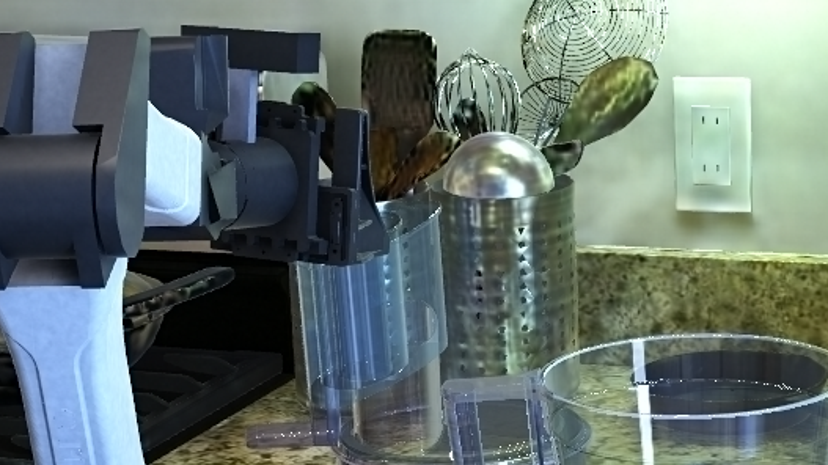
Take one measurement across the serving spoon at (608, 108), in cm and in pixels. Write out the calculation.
True size ≈ 5.2 cm
Edges: (581, 81), (625, 125)
Size in the image = sqrt((625 - 581)^2 + (125 - 81)^2) = 62 px
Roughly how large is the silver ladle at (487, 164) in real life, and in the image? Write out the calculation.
True size ≈ 7.9 cm
Edges: (446, 164), (547, 164)
Size in the image = 547 - 446 = 101 px
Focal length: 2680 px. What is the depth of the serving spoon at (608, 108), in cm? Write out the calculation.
Distance from the camera = focal length * true size / size in the image = 2680 * 5.2 / 62 = 224.8 cm
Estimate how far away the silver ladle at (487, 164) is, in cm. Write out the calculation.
Distance from the camera = focal length * true size / size in the image = 2680 * 7.9 / 101 = 209.6 cm
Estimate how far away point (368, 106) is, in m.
2.25
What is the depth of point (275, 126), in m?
1.71
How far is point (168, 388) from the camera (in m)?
2.25
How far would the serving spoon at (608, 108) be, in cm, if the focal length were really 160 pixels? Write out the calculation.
Distance from the camera = focal length * true size / size in the image = 160 * 5.2 / 62 = 13.4 cm
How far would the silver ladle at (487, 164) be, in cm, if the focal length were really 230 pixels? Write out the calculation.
Distance from the camera = focal length * true size / size in the image = 230 * 7.9 / 101 = 18.0 cm
